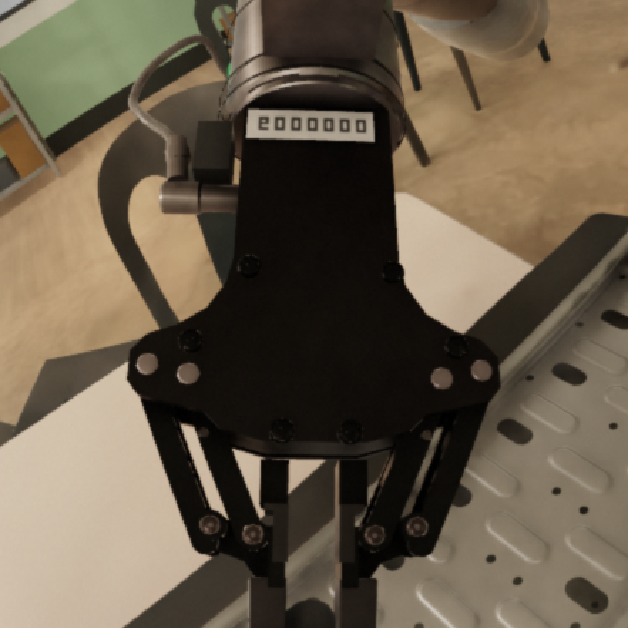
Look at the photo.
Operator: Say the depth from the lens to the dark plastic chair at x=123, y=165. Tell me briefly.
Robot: Estimated at 111.8 cm.
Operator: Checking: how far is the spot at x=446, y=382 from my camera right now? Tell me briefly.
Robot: The camera is 15.5 cm from the spot at x=446, y=382.
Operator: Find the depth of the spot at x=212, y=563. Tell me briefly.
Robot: 26.6 cm from the camera.
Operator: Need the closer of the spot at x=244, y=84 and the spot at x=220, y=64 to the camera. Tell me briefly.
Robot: The spot at x=244, y=84.
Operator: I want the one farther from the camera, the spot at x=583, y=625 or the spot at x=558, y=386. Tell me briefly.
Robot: It's the spot at x=558, y=386.
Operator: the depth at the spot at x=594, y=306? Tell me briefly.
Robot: I'd estimate 29.7 cm.
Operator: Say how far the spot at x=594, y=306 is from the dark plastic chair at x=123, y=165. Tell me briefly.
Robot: About 98.0 cm.
